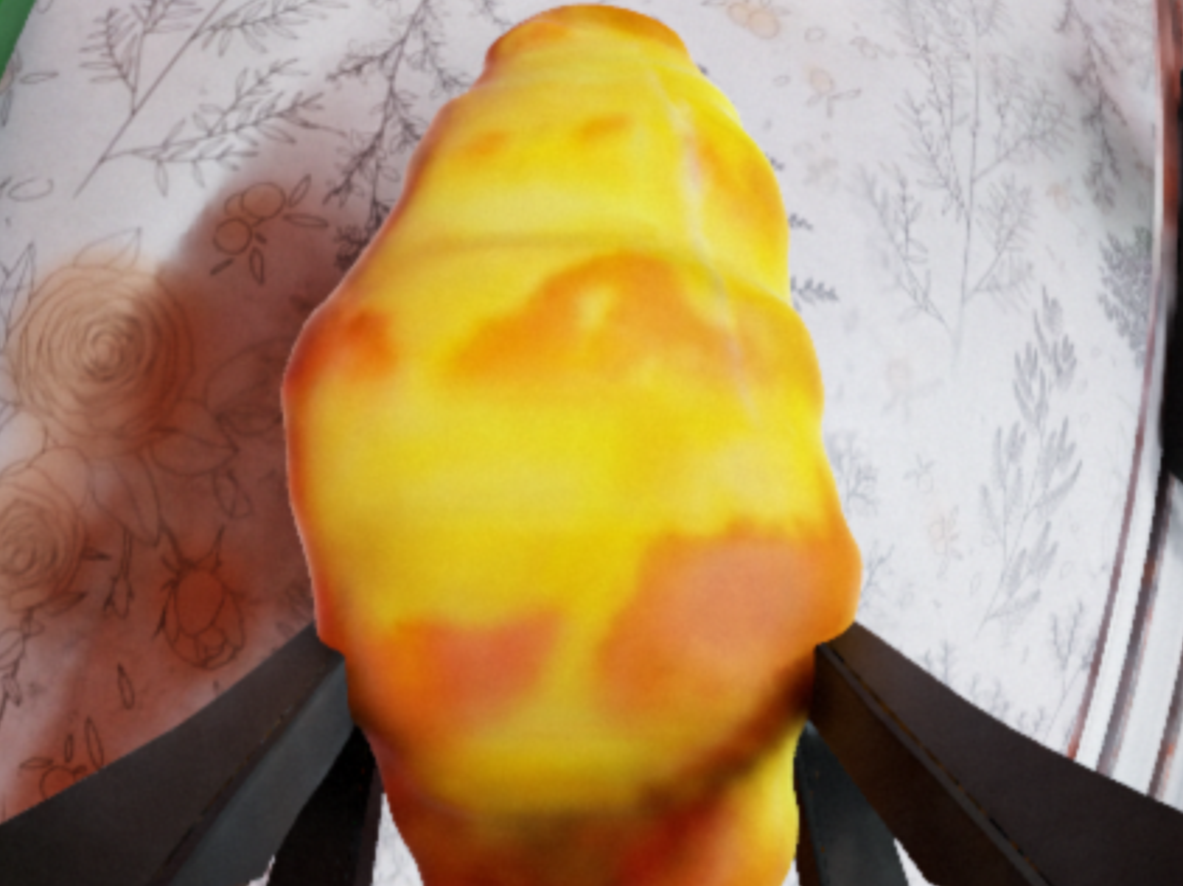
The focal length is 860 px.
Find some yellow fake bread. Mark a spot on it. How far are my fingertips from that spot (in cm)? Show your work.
Where the fingertips would meet: at (577, 639), depth: about 9.8 cm
Yellow fake bread: at (500, 539), depth: about 7.5 cm
Forward = object depth - fingertip depth = 7.5 - 9.8 = -2.3 cm
Right of the fingertips: about -0.7 cm
Down from the fingertips: about -1.6 cm
Total distance = sqrt(forward^2 + right^2 + down^2) = sqrt((-2.3)^2 + (-0.7)^2 + (-1.6)^2) = 2.9 cm
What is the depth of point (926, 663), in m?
0.194
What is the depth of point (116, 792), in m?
0.050
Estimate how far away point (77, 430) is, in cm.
15.5
